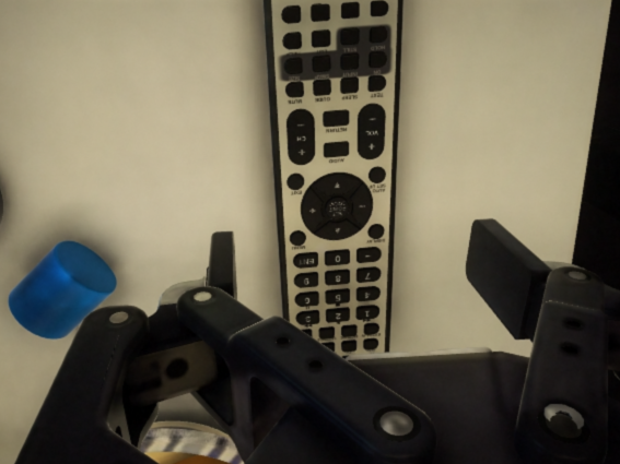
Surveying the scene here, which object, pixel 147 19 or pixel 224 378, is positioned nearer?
pixel 224 378

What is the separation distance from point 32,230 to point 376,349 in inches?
6.58

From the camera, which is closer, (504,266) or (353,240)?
(504,266)

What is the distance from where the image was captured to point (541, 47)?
0.22 m

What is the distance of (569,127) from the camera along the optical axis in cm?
23.6

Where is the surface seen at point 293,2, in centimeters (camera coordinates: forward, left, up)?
(17.7, 0.6, 8.0)

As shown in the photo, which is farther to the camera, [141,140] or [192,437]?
[192,437]

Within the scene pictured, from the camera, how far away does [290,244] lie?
0.22 metres

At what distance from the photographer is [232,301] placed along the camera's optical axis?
0.11 meters

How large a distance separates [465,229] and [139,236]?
15.4 centimetres

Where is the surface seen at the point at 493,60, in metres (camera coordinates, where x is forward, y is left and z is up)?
(0.218, -0.076, 0.072)

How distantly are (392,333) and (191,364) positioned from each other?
172mm

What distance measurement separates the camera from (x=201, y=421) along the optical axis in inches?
10.98

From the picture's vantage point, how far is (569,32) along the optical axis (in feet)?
0.71

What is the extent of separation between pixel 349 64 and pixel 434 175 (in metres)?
0.07

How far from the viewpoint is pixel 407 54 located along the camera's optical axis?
0.696 ft

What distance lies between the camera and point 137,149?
212mm

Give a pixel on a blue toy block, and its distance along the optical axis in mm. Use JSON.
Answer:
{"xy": [86, 274], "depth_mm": 210}
